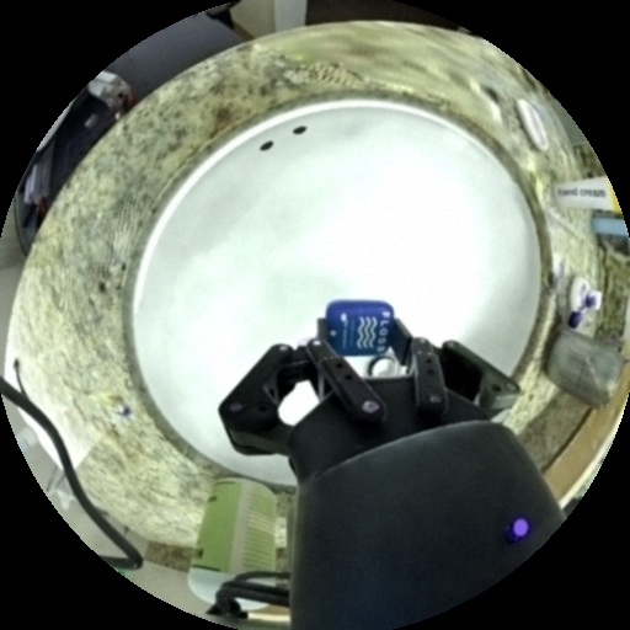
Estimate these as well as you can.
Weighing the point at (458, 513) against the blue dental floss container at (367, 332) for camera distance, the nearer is the point at (458, 513).
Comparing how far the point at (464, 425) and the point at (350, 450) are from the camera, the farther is the point at (350, 450).
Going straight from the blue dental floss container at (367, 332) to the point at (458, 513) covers 14.2 cm.
